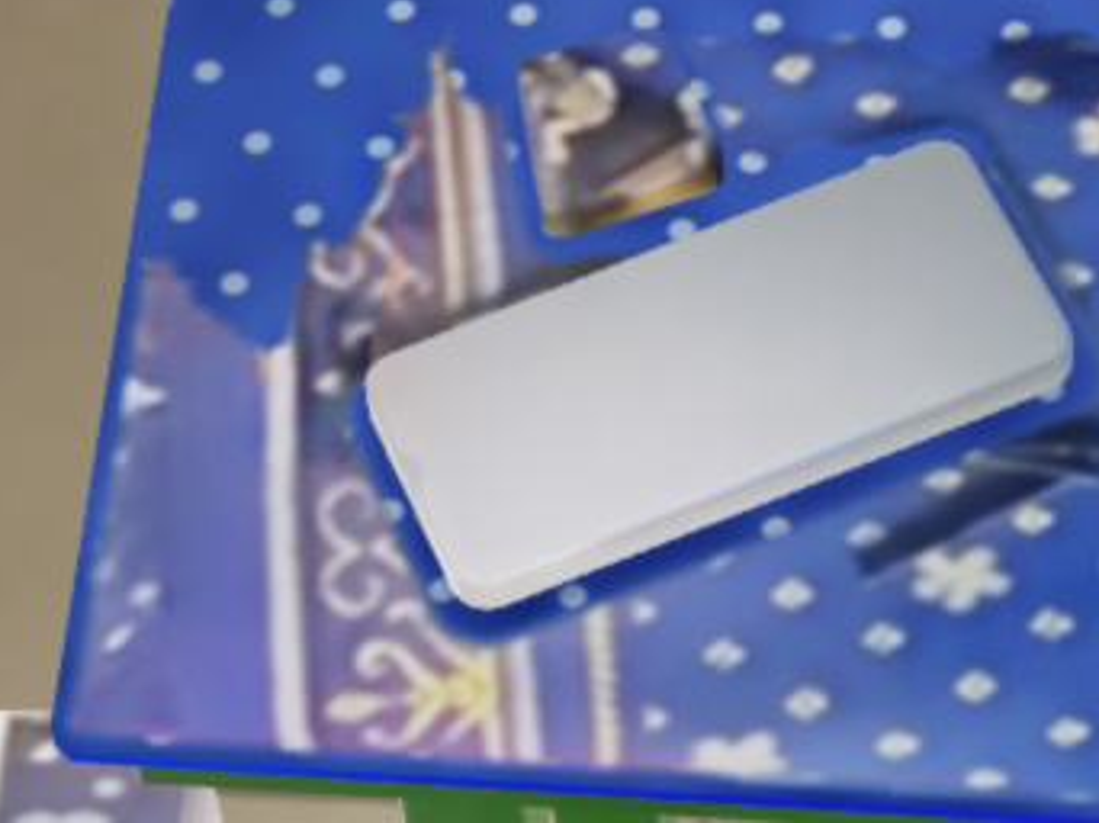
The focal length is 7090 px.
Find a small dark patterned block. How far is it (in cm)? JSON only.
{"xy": [625, 101], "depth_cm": 169.8}
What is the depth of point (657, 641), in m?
1.615
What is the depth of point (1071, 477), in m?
1.634
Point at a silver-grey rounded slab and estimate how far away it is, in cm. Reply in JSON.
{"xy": [711, 422], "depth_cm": 163.8}
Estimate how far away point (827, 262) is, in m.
1.663
